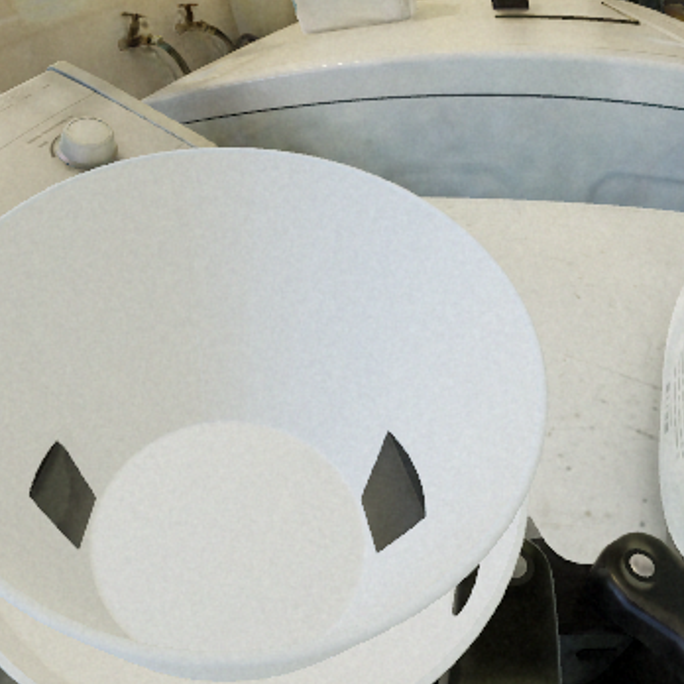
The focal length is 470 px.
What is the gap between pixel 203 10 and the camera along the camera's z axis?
888 mm

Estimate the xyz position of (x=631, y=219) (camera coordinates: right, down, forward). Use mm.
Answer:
(201, -77, 274)

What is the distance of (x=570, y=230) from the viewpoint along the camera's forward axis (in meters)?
0.275

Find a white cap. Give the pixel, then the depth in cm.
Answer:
(213, 598), 7.5 cm

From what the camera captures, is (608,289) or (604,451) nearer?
(604,451)

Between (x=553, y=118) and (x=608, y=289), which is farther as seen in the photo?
(x=553, y=118)

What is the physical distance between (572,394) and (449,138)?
0.913ft

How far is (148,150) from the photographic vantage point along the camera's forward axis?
298mm

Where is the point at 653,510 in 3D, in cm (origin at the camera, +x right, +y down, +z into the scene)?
(12.4, 6.4, 14.9)

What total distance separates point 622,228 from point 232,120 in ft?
1.210

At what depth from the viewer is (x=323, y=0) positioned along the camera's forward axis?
21.14 inches

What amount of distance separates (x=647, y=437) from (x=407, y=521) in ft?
0.528

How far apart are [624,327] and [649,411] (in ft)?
0.169

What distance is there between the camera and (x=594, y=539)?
148 millimetres

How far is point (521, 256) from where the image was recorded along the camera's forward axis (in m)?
0.265

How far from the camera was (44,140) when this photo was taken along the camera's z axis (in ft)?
0.832

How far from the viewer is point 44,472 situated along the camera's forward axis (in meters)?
0.057
